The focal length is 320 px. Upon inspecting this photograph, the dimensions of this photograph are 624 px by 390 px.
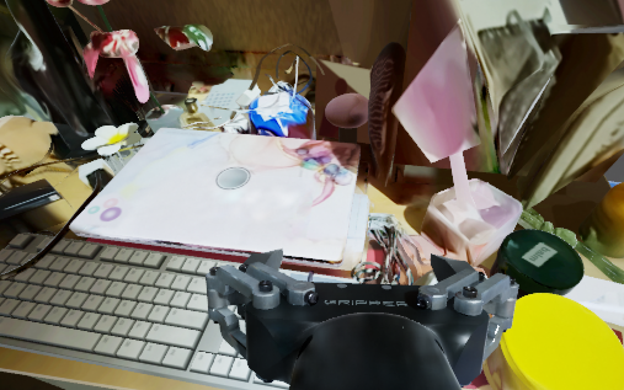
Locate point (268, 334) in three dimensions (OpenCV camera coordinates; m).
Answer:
(-0.014, 0.048, 0.106)

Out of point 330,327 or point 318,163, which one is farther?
point 318,163

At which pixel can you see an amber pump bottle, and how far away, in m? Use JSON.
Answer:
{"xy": [620, 229], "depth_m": 0.333}

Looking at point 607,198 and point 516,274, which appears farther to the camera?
point 607,198

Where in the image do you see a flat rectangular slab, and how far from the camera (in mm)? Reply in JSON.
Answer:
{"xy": [325, 219], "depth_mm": 390}

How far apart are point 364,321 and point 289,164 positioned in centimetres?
40.1

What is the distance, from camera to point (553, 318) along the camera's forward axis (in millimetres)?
245

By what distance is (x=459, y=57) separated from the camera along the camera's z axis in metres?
0.316

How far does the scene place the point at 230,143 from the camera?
0.523 metres

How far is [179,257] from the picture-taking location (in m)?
0.392

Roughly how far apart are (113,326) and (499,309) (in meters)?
0.365

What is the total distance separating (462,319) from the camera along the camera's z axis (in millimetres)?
106

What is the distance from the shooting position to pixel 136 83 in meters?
0.531

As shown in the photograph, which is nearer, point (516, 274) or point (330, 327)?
point (330, 327)

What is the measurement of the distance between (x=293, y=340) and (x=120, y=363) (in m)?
0.301

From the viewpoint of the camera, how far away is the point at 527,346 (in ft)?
0.756

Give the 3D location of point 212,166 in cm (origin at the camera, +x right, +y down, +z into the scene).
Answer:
(-14.0, -3.8, 48.3)

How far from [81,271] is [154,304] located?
105 millimetres

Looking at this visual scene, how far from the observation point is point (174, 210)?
42.3cm
